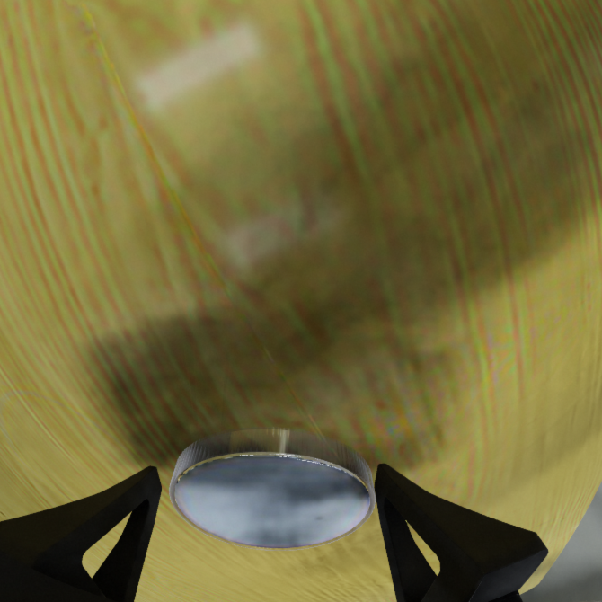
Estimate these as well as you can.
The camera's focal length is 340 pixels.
### How far is the round jar lid near <255, 464> from me, looking through this camera in cm? No need to be exact. Say it as you would aloud.
Eleven centimetres.

### What's the distance to the surface at <358, 491> from the camera position in cm? No need to be exact. Say it as you would aloud.
Twelve centimetres.

### Between the surface at <16, 72> and the surface at <195, 545>, what's closest to the camera?
The surface at <16, 72>.

### Distance from the surface at <358, 491> to the round jar lid near <255, 464> in cm? No need to be exact. Say it as you would aloud.
Four centimetres.

### how far is the surface at <369, 193> from the surface at <16, 72> in real life
(in cm) No need to be exact. Say it as you would aloud.
Twelve centimetres.

